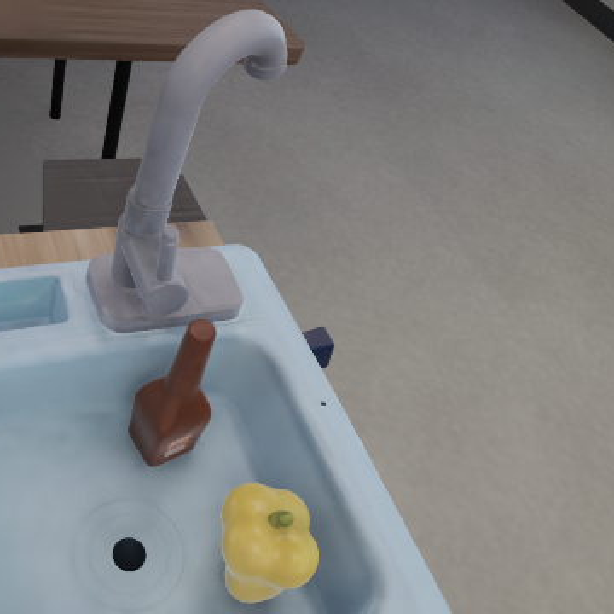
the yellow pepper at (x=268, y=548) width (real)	1.7 inches
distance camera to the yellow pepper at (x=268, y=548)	12.7 inches
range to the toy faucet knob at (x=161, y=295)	13.8 inches
